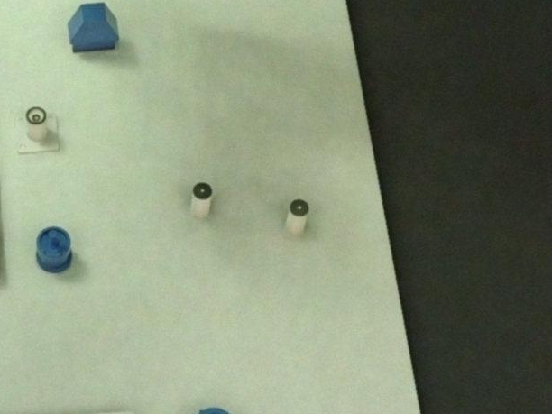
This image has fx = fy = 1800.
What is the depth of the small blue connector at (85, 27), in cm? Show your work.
True size ≈ 2.1 cm
Endpoints: (67, 29), (117, 24)
Size in the image = √((117 − 67)² + (29 − 24)²) = 50 px
Distance from the camera = focal length × true size ÷ size in the image = 1800 × 2.1 ÷ 50 = 75.6 cm
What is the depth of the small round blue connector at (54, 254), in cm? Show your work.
True size ≈ 2.0 cm
Endpoints: (54, 226), (54, 273)
Size in the image = 273 − 226 = 47 px
Distance from the camera = focal length × true size ÷ size in the image = 1800 × 2.0 ÷ 47 = 76.6 cm
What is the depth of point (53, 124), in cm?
75.5
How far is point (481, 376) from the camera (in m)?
0.72
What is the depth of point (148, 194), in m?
0.74
